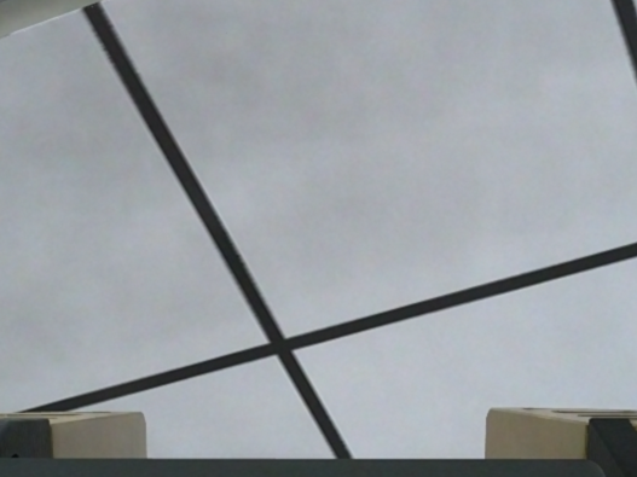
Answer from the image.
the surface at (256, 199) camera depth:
12.0 in
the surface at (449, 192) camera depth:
11.8 in
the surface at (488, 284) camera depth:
12.4 in
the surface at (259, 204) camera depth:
12.0 in
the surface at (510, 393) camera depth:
13.2 in
